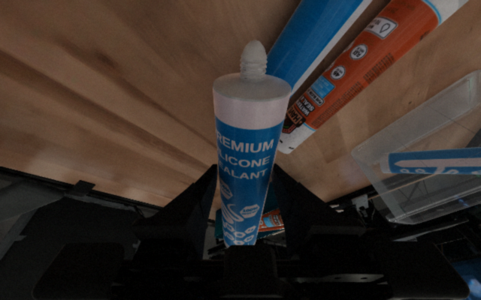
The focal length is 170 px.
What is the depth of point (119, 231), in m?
0.848
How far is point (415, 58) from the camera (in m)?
0.224
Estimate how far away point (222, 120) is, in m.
0.099
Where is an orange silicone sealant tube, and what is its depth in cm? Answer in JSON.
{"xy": [382, 43], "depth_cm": 15.7}
